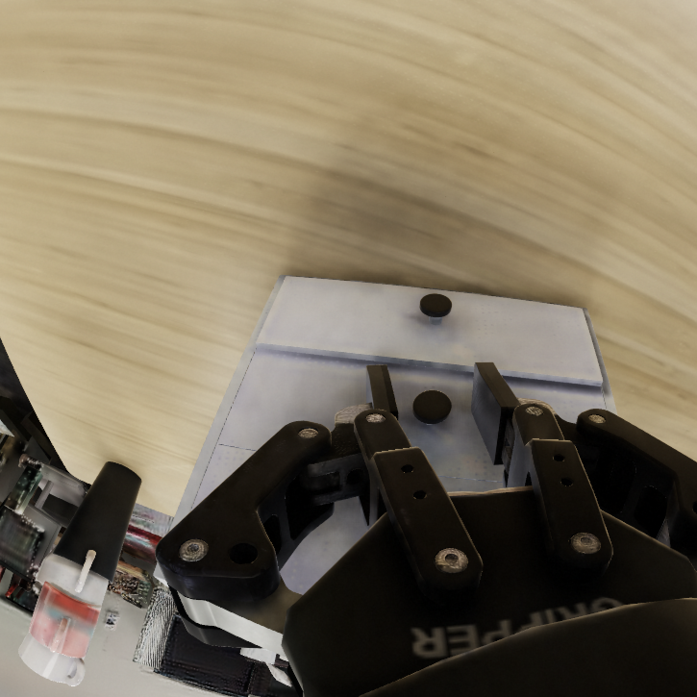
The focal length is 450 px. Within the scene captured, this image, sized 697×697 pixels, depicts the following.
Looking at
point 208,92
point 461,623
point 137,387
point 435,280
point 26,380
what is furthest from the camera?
point 26,380

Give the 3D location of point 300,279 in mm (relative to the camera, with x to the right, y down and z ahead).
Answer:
(-24, -35, 228)

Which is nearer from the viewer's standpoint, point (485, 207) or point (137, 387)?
point (485, 207)

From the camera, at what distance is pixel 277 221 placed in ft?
0.70

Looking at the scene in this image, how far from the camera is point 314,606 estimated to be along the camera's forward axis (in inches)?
2.66

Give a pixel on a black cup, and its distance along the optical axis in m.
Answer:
[105,495], 0.430 m

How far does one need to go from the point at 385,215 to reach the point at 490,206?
0.159 ft

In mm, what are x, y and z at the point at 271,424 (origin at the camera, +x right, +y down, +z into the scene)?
(-29, 29, 169)

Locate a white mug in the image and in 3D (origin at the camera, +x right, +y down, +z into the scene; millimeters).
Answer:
(56, 575), at (-297, 228, 354)

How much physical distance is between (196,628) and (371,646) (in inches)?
1.67

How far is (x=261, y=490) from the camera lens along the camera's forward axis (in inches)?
3.72

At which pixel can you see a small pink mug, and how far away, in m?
[56, 610], 0.327 m

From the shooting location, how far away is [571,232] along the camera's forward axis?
0.618ft

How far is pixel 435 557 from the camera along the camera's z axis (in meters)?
0.07

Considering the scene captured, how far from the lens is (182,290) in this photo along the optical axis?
0.26m

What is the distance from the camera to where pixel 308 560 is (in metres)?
0.13

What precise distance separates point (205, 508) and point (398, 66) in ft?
0.54

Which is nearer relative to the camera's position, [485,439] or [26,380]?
[485,439]

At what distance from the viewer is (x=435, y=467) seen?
154 mm

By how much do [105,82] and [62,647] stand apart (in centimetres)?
47.6
